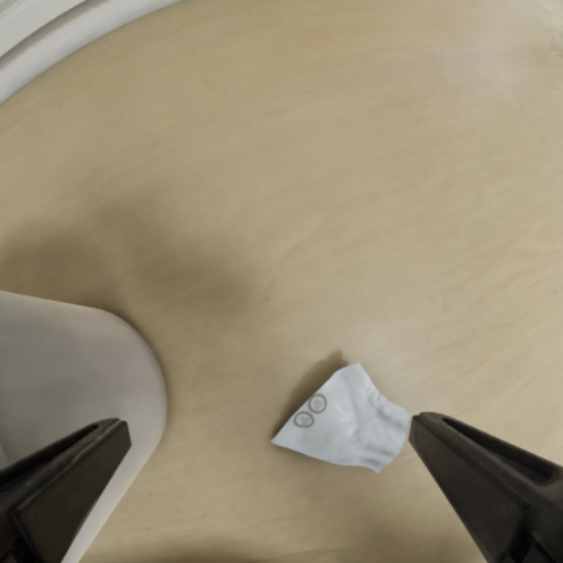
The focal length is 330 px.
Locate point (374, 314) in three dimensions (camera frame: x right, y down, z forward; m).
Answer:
(0.089, 0.031, 0.302)

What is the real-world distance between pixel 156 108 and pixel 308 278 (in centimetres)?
26.5

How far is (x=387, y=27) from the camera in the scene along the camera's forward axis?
350mm

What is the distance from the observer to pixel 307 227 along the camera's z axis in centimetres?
31.1

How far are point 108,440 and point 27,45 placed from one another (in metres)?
0.54

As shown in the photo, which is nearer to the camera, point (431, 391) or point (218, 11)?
point (431, 391)

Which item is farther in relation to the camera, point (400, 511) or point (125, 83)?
point (125, 83)

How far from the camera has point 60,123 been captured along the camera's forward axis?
1.062 feet

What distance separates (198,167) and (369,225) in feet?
0.60

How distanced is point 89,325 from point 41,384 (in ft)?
0.33

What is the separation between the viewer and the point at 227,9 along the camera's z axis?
349 millimetres

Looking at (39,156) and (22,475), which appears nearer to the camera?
(22,475)

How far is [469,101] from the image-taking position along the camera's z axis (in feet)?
1.11

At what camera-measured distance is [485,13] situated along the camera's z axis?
14.60 inches

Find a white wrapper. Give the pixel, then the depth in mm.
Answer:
(344,414), 256 mm

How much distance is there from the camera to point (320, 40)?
0.34m

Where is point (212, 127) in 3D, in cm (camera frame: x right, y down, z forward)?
(-7.2, -16.9, 32.3)

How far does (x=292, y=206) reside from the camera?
1.027 feet
